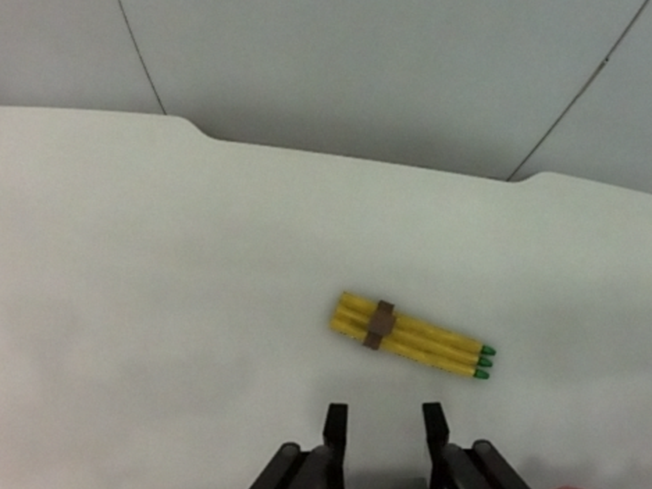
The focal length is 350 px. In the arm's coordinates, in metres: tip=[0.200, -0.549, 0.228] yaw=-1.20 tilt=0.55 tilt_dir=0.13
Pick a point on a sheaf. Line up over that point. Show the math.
Sheaf: at (402, 327)
Going straight down, the gripper lands at: (352, 394)
Gap right in the image: about 0.037 m
Gap up in the image: about 0.054 m
Image right, in the arm's axes = (cos(yaw), sin(yaw)) = (cos(-1.20), sin(-1.20)) = (0.362, -0.932)
Image up, in the arm's axes = (-sin(yaw), cos(yaw)) = (0.932, 0.362)
Move = gap right * image right + gap up * image up = 0.037 * (0.362, -0.932) + 0.054 * (0.932, 0.362) = (0.064, -0.015) m
Goal = tip + move = (0.200, -0.549) + (0.064, -0.015) = (0.264, -0.564) m
Length of the move = sqrt(0.064^2 + (-0.015)^2) = 0.066 m
Lined up before the move (within 0.02 m)? 0.066 >= 0.02, so no
